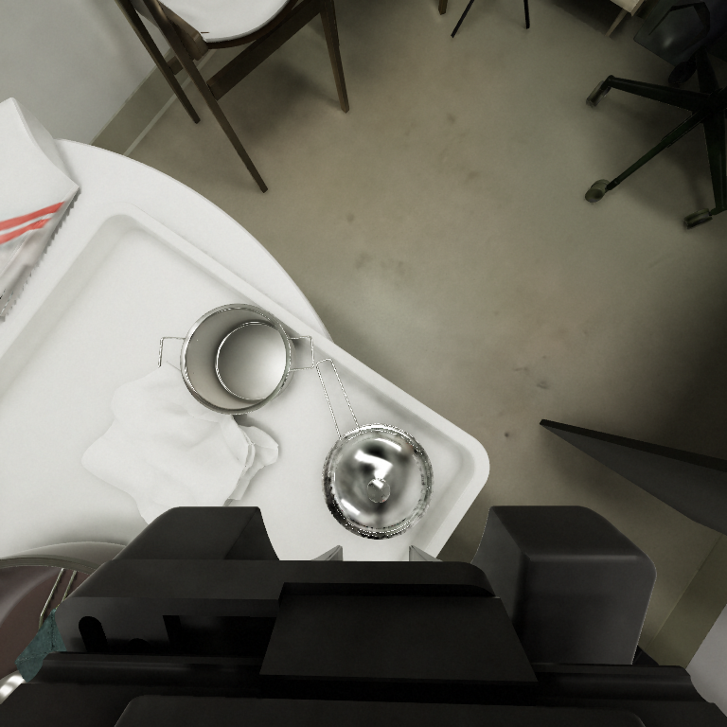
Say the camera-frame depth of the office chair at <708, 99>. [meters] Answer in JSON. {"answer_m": 0.846}
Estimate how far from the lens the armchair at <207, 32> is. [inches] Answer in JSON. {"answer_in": 23.4}
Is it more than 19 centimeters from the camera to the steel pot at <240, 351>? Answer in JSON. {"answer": true}
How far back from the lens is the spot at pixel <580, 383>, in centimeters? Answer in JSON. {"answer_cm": 97.1}
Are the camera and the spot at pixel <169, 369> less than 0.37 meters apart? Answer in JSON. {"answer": true}
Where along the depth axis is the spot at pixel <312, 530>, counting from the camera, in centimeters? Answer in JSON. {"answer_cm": 23.9}
